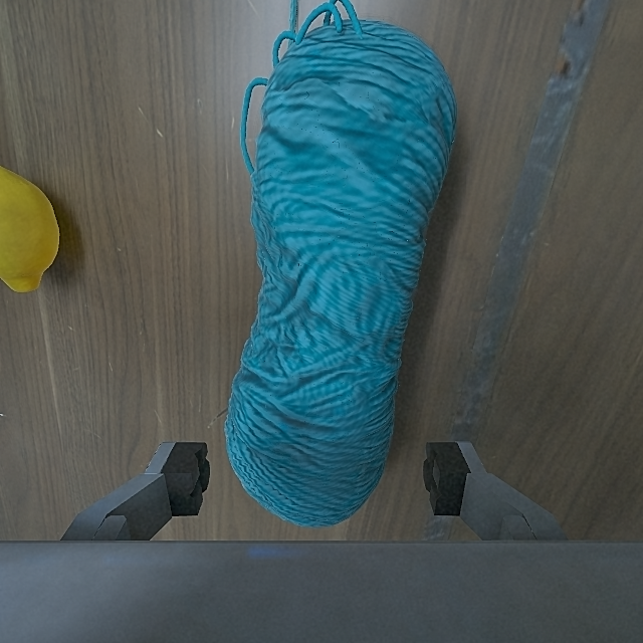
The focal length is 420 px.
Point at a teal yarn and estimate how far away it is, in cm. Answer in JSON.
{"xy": [353, 265], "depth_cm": 17.9}
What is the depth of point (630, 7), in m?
0.211
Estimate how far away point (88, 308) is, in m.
0.346
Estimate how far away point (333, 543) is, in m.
0.095
